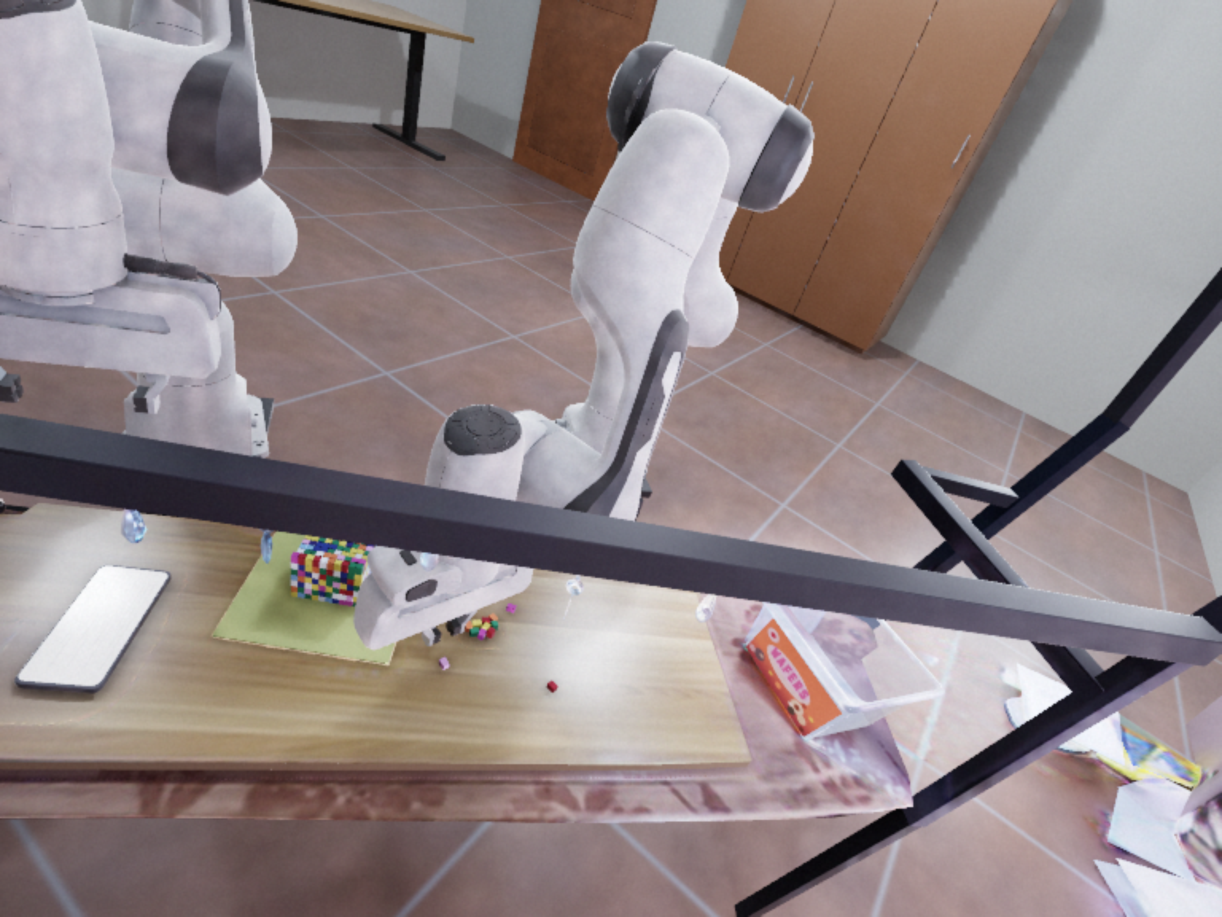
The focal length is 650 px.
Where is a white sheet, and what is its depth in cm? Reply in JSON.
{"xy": [1141, 823], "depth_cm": 145.9}
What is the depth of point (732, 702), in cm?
83.7
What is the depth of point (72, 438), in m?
0.376
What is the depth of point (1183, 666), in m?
0.612
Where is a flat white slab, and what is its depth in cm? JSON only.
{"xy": [83, 651], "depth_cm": 65.4}
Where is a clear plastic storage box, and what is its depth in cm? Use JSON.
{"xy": [858, 682], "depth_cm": 91.3}
